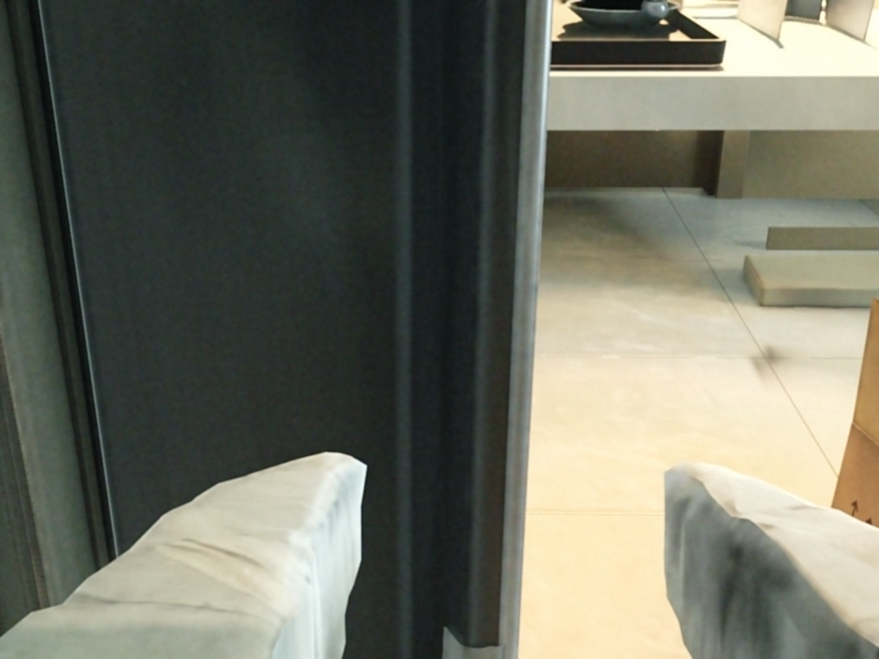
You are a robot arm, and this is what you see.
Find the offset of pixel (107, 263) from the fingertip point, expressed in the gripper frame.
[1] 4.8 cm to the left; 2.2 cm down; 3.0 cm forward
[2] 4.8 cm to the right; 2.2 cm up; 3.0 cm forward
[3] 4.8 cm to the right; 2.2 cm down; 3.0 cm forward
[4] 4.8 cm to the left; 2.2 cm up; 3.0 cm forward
4
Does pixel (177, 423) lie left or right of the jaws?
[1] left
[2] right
1
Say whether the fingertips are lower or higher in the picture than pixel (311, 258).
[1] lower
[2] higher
1
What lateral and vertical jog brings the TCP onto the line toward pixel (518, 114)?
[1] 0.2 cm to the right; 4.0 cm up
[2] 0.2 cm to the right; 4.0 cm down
1
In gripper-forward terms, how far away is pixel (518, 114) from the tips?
1.4 cm
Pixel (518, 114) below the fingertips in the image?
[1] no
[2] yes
1
